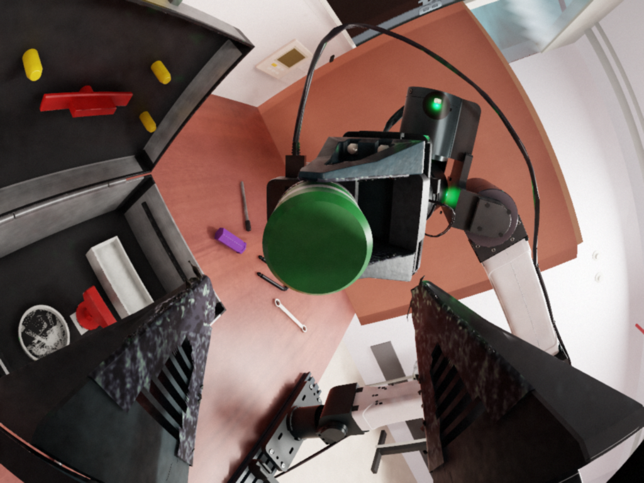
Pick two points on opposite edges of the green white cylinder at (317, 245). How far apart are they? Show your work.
Real size ≈ 5.1 cm
Opposite edges: (286, 190), (343, 289)
Size in the image = √((343 - 286)² + (289 - 190)²) = 114 px
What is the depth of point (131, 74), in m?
0.16
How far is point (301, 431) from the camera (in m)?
0.44
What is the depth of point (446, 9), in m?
0.66
